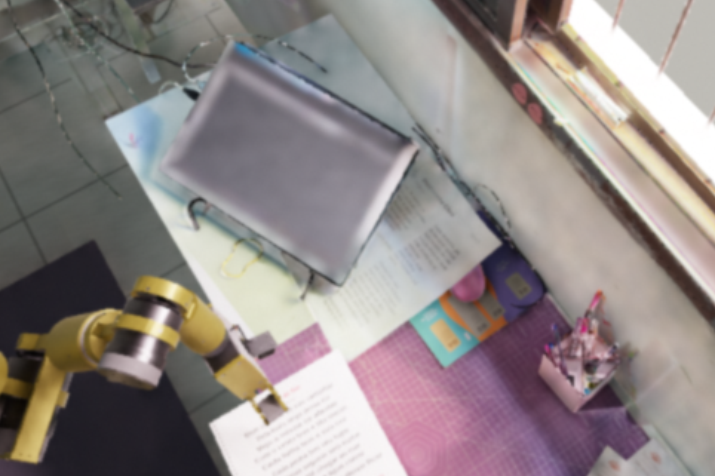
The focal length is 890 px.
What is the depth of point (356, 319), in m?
1.370
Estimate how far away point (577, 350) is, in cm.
129.8
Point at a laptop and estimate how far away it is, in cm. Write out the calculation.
Location: (325, 218)
Opposite edges: (247, 228), (329, 90)
Apparent span = √((329 − 247)² + (228 − 90)²) = 161 px
True span ≈ 25.2 cm
Distance = focal length × true span / apparent span = 890 × 25.2 / 161 = 139.3 cm
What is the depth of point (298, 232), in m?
1.376
